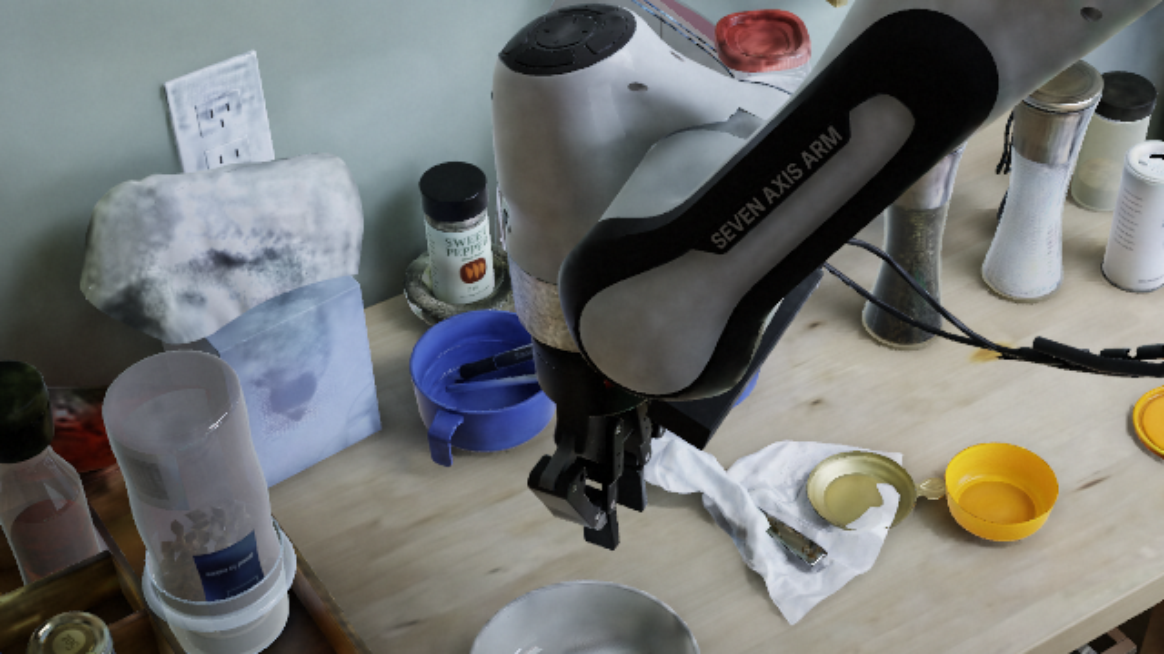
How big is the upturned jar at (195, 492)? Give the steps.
Actual size ≈ 15.8 cm
Opposite edges: (159, 354), (223, 599)
Size in the image = √((223 − 159)² + (599 − 354)²) = 253 px
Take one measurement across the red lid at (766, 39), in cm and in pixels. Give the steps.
Actual size ≈ 6.7 cm
Opposite edges: (714, 45), (808, 36)
Size in the image = √((808 − 714)² + (45 − 36)²) = 94 px
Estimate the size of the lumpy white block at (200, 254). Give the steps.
Actual size ≈ 18.4 cm
Opposite edges: (81, 271), (363, 231)
Size in the image = √((363 − 81)² + (271 − 231)²) = 285 px
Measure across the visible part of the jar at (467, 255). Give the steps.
Actual size ≈ 4.6 cm
Opposite edges: (429, 259), (490, 253)
Size in the image = √((490 − 429)² + (259 − 253)²) = 61 px
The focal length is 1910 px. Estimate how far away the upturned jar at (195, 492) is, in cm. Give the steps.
Depth = focal length × actual size / size in the image = 1910 × 15.8 / 253 = 119.3 cm
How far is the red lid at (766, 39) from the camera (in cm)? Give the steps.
Depth = focal length × actual size / size in the image = 1910 × 6.7 / 94 = 136.1 cm
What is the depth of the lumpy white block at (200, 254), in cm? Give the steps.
Depth = focal length × actual size / size in the image = 1910 × 18.4 / 285 = 123.3 cm
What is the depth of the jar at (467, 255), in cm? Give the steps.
Depth = focal length × actual size / size in the image = 1910 × 4.6 / 61 = 144.0 cm
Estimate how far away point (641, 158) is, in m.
0.952
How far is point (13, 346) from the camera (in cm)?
132.6
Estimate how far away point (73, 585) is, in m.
1.233
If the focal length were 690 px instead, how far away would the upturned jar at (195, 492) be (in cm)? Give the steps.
Depth = focal length × actual size / size in the image = 690 × 15.8 / 253 = 43.1 cm
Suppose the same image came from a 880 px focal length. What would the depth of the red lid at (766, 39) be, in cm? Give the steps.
Depth = focal length × actual size / size in the image = 880 × 6.7 / 94 = 62.7 cm
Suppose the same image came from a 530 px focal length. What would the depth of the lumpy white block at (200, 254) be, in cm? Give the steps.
Depth = focal length × actual size / size in the image = 530 × 18.4 / 285 = 34.2 cm
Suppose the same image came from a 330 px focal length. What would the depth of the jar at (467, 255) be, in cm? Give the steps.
Depth = focal length × actual size / size in the image = 330 × 4.6 / 61 = 24.9 cm
